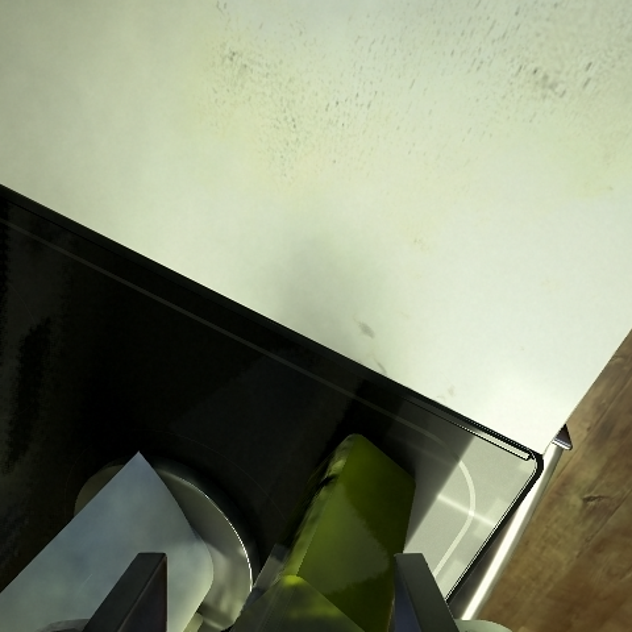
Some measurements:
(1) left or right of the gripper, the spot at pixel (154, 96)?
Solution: Left
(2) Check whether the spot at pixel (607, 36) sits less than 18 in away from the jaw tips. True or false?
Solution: True
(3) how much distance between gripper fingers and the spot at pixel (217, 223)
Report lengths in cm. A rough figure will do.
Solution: 24 cm
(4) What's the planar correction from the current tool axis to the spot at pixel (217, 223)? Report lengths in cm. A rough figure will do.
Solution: Left by 5 cm / up by 14 cm
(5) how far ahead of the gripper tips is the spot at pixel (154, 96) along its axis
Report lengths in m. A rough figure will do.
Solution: 0.17 m
